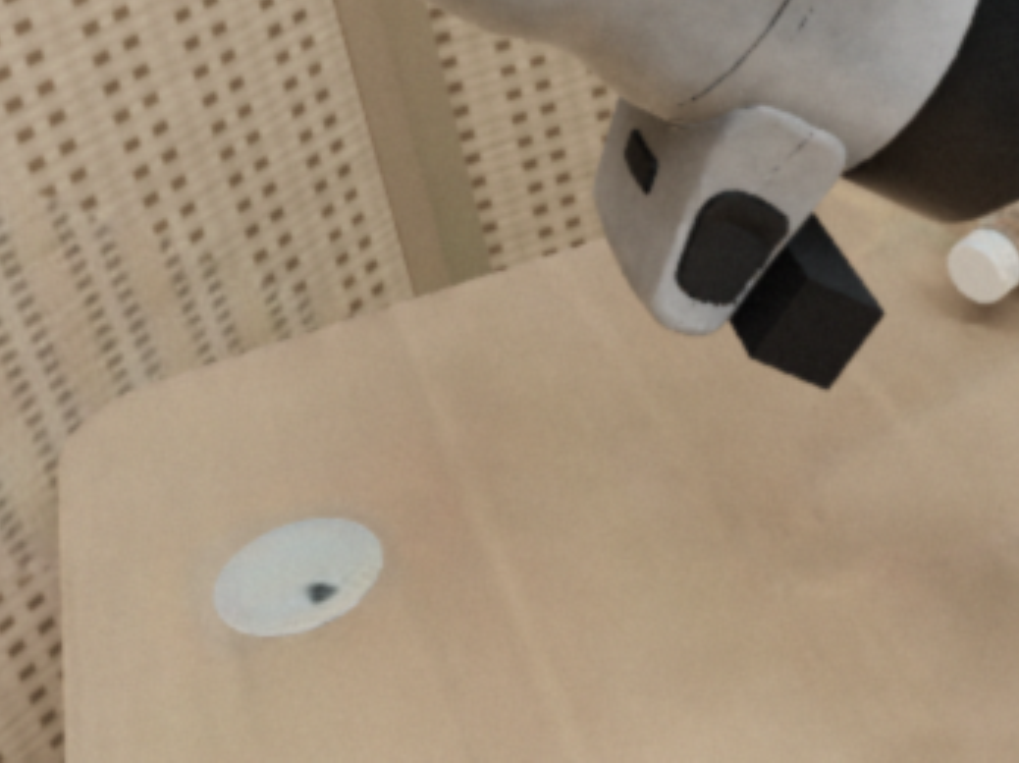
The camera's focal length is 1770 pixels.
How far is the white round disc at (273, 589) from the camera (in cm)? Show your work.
Real size ≈ 7.2 cm
Edge pixels: (218, 617), (376, 538)
Size in pixels = √((376 - 218)² + (617 - 538)²) = 177 px
Depth = focal length · real size / size in pixels = 1770 · 7.2 / 177 = 72.0 cm
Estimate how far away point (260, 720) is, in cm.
66.3
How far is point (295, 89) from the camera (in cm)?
114.6
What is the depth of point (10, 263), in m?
1.004
